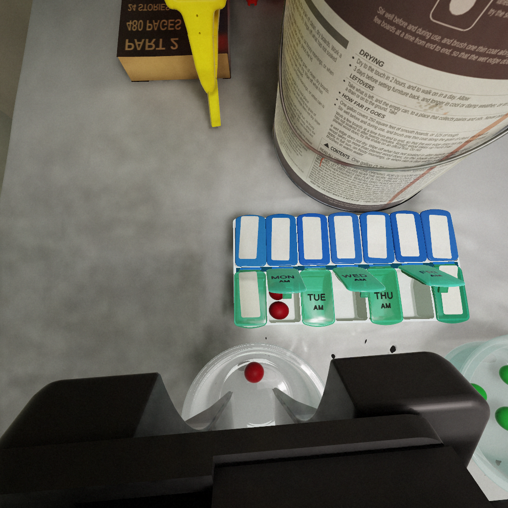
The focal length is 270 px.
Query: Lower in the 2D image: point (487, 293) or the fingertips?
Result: the fingertips
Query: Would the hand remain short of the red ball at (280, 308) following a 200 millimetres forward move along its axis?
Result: no
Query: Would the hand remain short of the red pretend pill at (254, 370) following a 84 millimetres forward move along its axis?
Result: no
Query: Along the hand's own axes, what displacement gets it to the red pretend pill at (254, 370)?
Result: 4 millimetres to the right, then 40 millimetres down, then 55 millimetres forward
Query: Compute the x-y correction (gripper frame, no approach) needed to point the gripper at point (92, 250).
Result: 143 millimetres to the left, then 30 millimetres up
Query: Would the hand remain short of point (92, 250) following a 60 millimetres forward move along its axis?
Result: yes
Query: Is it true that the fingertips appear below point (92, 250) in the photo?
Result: yes
